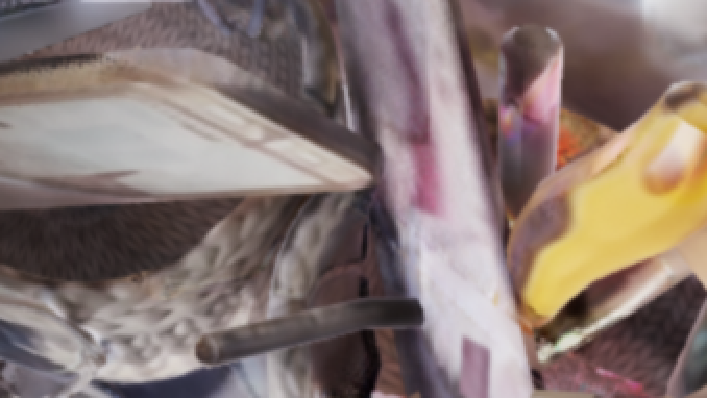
Input: How much distance separates the camera from the flat slab at (13, 109)?
Options: 13 in | 31 in | 20 in
Output: 13 in
Input: How much distance separates the camera from the spot at pixel (28, 296)?
Options: 33 in | 14 in | 9 in | 21 in
Output: 14 in
Input: How much distance separates the camera from the tall thin card at (428, 92)?
Options: 6 in | 14 in
Output: 14 in
Input: How much distance separates the camera from the spot at pixel (128, 82)?
Options: 25 in | 12 in
Output: 12 in
